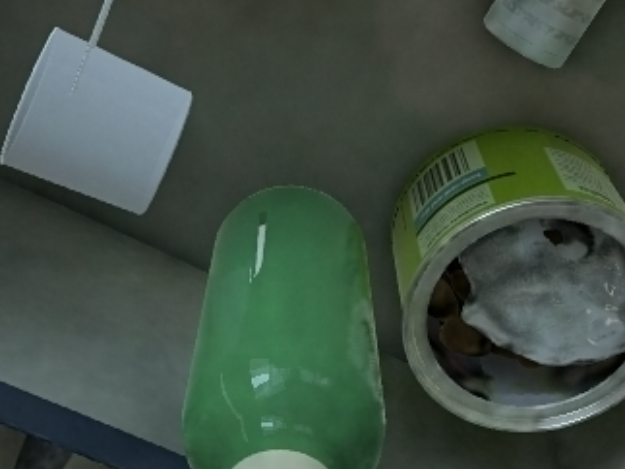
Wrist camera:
(1) Would you say the green bottle located at <295, 386> or the white plastic cup located at <136, 113> is farther from the camera? Answer in a sentence.
Solution: The white plastic cup, it's more distant.
(2) Quick one: the spot at <306, 212> or the spot at <117, 268>, which is farther out from the camera? Answer in a sentence.
Solution: My answer is the spot at <117, 268>.
(3) Checking: how far is the spot at <238, 111> from my camera right now (centimetres)? Tell me briefly.
Solution: About 33.6 cm.
(4) what is distance of the spot at <8, 357> to the camera
[centimetres] Answer in a sentence.
Solution: I'd estimate 27.4 cm.
(5) I'd like the distance from the camera to the spot at <451, 208>. [centimetres] Tell me briefly.
Solution: Somewhere near 30.4 cm.
(6) Estimate depth: the spot at <264, 82>. [centimetres] Tell me briefly.
Solution: Estimated at 33.1 cm.
(7) How far does the spot at <318, 163> lie from the point of view of this shot (centimetres)? Tell me briefly.
Solution: Depth: 34.5 cm.
(8) What is the Euclidean distance between the green bottle located at <295, 386> and the white plastic cup located at <136, 113> (centimetres)? Tell me briefly.
Solution: About 12.0 cm.
